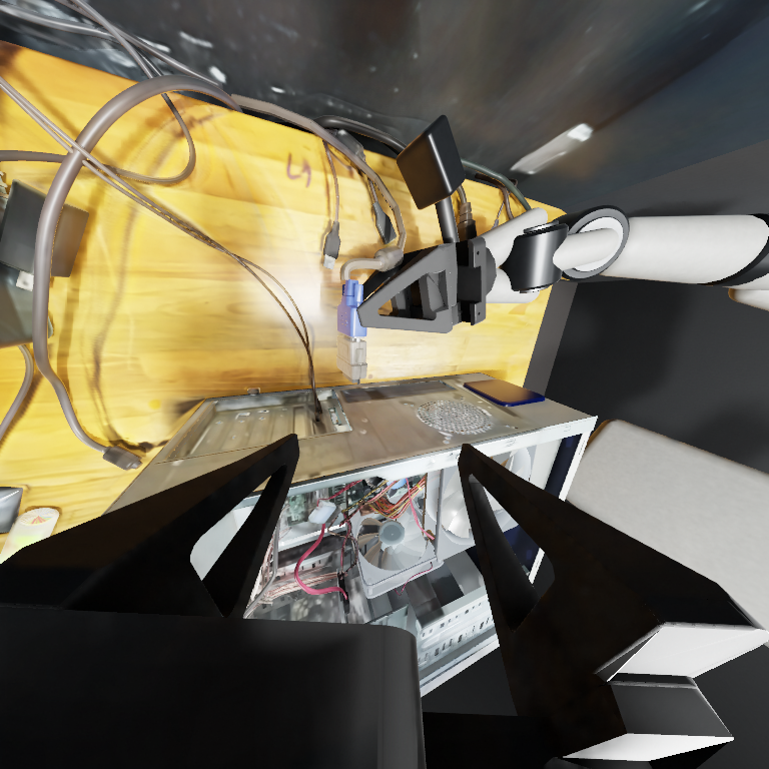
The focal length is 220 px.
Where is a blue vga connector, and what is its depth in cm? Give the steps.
Position in the image: (351, 339)
Edges: (351, 280), (351, 382)
Size in the image = 382 − 280 = 102 px
True size ≈ 7.9 cm
Depth = focal length × true size / size in the image = 220 × 7.9 / 102 = 17.0 cm
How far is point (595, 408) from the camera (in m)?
1.493
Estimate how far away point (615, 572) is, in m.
0.042
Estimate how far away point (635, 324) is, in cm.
128.1
